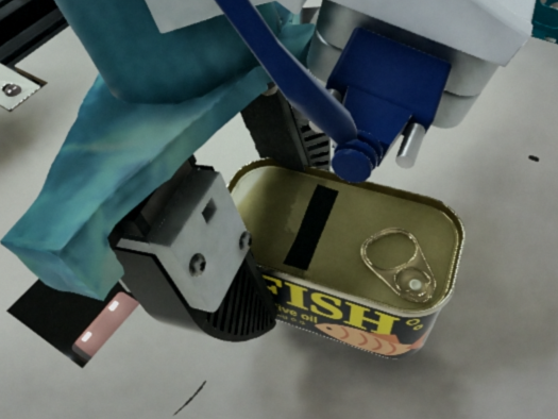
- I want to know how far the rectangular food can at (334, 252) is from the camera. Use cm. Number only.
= 21.0
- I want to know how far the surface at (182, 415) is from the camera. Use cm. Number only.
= 25.3
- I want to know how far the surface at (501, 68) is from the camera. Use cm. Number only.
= 40.1
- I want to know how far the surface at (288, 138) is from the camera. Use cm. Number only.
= 22.2
